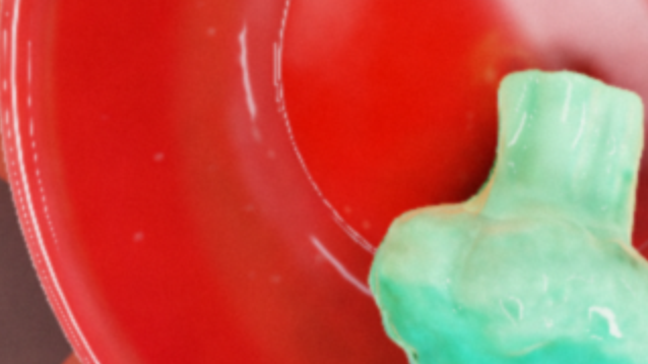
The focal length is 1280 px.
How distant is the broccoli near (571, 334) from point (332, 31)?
Approx. 3.0 inches
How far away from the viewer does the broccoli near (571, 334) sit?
Approx. 7.9 inches
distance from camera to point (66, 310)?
Approx. 7.7 inches
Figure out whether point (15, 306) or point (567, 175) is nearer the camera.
Point (567, 175)
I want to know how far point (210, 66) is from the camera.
Approx. 9.2 inches
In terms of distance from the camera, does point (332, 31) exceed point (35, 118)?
Yep
